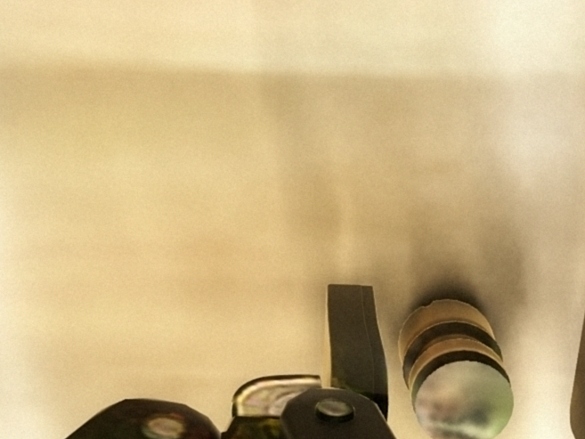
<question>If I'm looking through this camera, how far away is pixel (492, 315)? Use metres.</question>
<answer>Roughly 0.183 m from the viewpoint.</answer>
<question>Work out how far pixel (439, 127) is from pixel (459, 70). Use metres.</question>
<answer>I get 0.009 m.</answer>
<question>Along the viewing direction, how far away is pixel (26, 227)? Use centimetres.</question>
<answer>I'd estimate 17.8 cm.</answer>
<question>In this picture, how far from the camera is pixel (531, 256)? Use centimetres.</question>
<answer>Pixel (531, 256) sits about 18.0 cm away.</answer>
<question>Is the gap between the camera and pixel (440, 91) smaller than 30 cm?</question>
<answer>yes</answer>
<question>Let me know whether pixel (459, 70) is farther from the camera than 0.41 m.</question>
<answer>no</answer>
